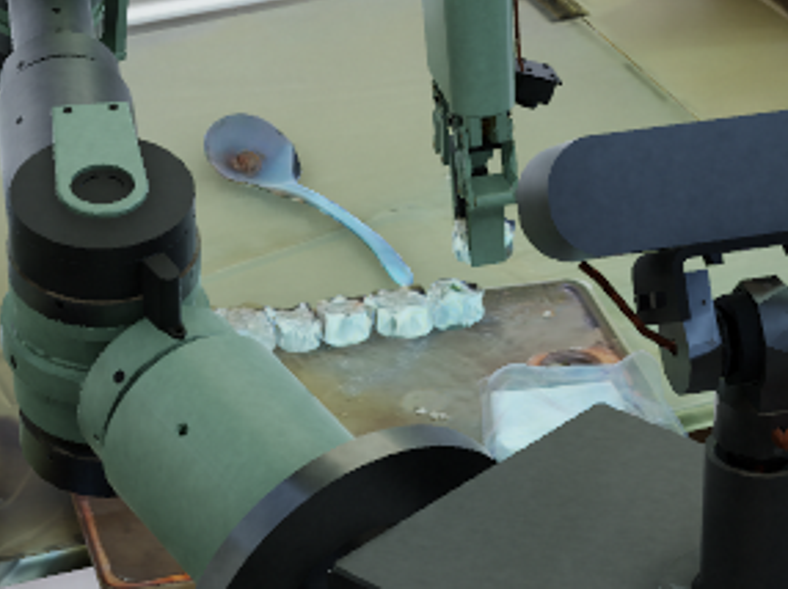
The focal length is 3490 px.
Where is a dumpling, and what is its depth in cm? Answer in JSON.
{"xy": [406, 301], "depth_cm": 224.6}
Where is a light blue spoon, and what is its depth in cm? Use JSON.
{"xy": [246, 147], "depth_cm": 250.6}
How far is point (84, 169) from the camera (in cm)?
157.4
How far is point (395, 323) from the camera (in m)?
2.237
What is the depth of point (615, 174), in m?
1.210
